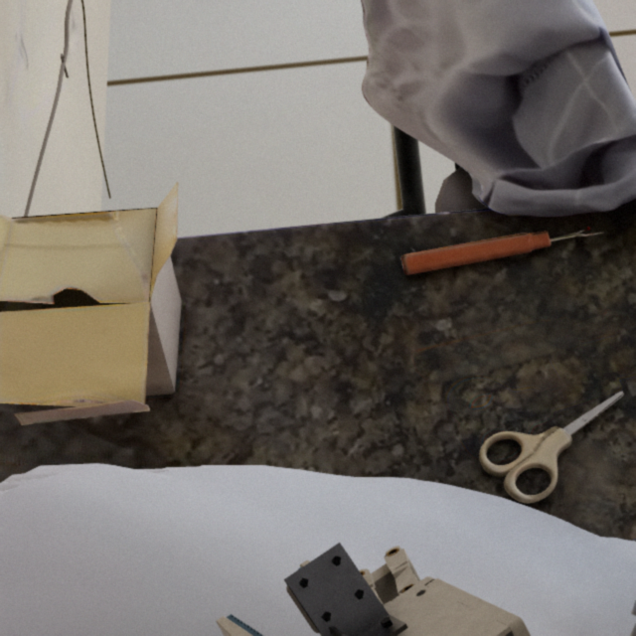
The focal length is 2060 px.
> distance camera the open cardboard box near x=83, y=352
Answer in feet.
4.2 feet
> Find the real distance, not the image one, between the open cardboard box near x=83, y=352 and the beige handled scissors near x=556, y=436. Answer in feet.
1.0 feet
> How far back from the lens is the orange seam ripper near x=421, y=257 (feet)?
4.6 feet
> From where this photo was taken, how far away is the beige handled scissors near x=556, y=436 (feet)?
4.3 feet
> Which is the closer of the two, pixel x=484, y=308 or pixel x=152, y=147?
pixel x=484, y=308
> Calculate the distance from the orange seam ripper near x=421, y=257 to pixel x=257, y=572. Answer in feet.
1.3 feet
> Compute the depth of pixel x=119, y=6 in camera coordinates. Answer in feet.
9.3 feet
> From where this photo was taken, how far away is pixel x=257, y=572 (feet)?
3.5 feet
